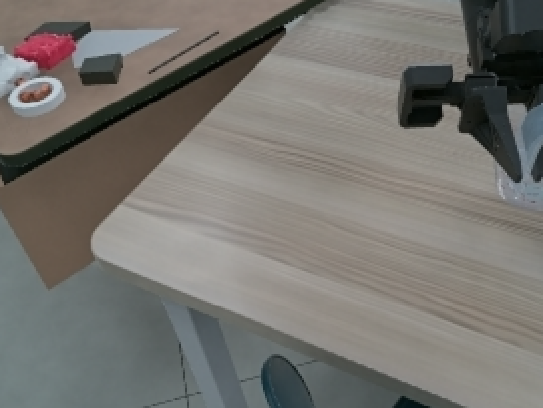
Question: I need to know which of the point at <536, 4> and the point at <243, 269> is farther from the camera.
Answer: I'd go with the point at <243, 269>.

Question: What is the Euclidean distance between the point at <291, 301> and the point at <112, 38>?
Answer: About 538 mm.

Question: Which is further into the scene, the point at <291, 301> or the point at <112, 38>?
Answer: It would be the point at <112, 38>.

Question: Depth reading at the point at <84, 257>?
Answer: The depth is 1108 mm.

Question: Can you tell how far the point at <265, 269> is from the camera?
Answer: Roughly 723 mm from the viewpoint.

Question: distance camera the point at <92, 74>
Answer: It's about 952 mm away.

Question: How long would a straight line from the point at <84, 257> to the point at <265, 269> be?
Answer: Best guess: 474 mm.

